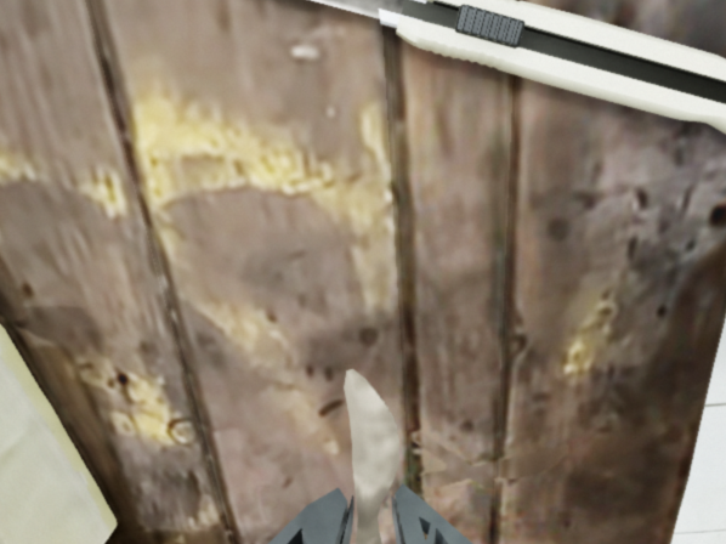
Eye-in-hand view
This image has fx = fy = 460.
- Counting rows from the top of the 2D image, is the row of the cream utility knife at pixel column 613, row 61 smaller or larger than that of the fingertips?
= smaller
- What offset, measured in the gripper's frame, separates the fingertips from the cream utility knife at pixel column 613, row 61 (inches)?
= right 3.0, then up 4.1, then forward 3.2
